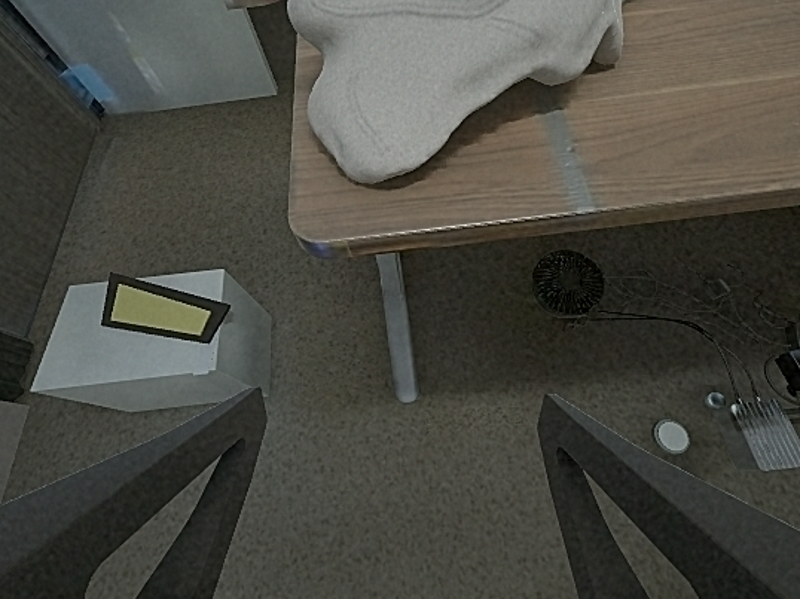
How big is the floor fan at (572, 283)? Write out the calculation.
Actual span ≈ 21.3 cm
Edge pixels: (531, 283), (605, 283)
Span in the image = 605 − 531 = 74 px
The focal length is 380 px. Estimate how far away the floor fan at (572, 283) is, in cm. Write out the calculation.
Depth = focal length × actual span ÷ span in the image = 380 × 21.3 ÷ 74 = 109.4 cm
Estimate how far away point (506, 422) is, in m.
1.04
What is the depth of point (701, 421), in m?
1.01
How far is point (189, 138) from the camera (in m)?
1.58
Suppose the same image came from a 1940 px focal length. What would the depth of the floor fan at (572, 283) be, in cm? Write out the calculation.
Depth = focal length × actual span ÷ span in the image = 1940 × 21.3 ÷ 74 = 558.4 cm
